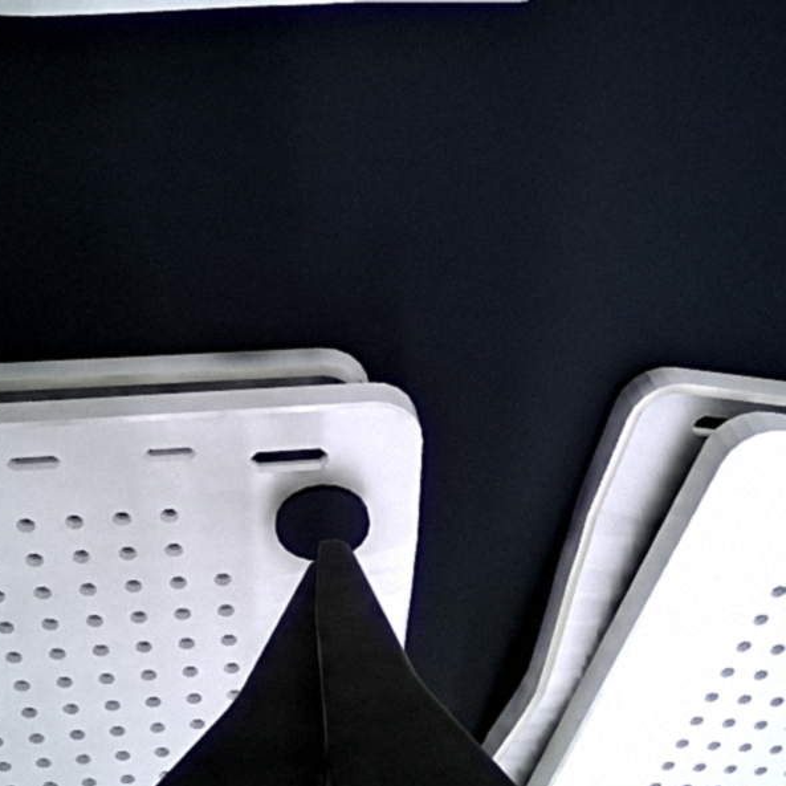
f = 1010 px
side offset from the jaws to the point at (574, 707): right by 4cm
side shift to align with the point at (133, 697): left by 3cm
the point at (133, 697) distance along gripper axis: 1cm
gripper advance to level with the point at (574, 707): 2cm
